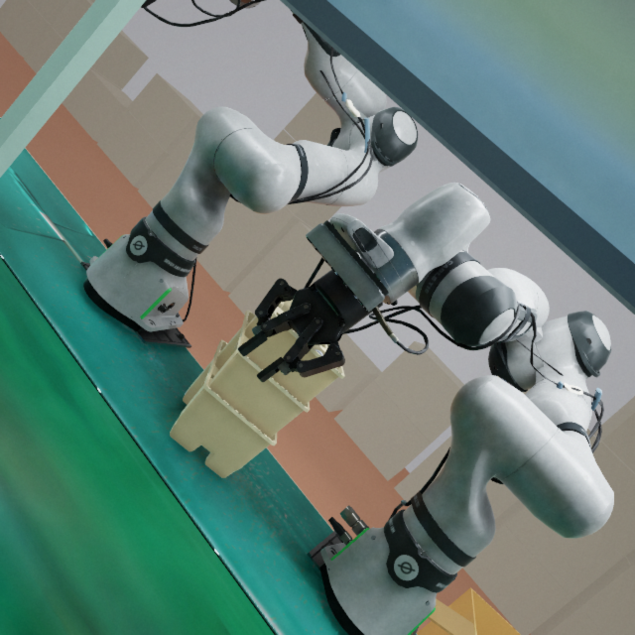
[INFO] the tan tray at (x=196, y=430) distance from viewpoint: 89.3 cm
[INFO] the point at (x=479, y=433) distance from viewpoint: 82.3 cm
[INFO] the point at (x=240, y=163) distance from viewpoint: 95.6 cm
[INFO] the point at (x=507, y=403) distance from viewpoint: 82.2 cm
[INFO] the point at (x=480, y=280) distance from viewpoint: 77.5 cm
[INFO] the point at (x=521, y=448) distance from viewpoint: 80.2 cm
[INFO] the point at (x=465, y=611) z-depth: 122.2 cm
[INFO] depth at the point at (x=458, y=404): 84.9 cm
